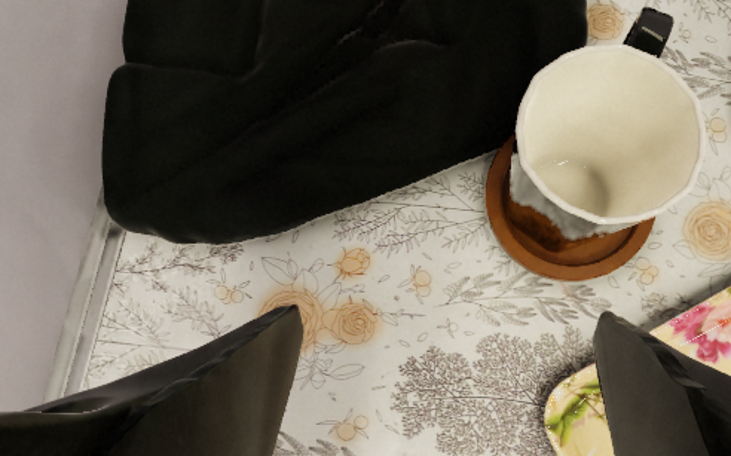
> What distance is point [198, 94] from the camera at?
34.5 cm
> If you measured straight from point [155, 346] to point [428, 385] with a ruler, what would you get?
17.6 cm
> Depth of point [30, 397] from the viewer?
40.5 cm
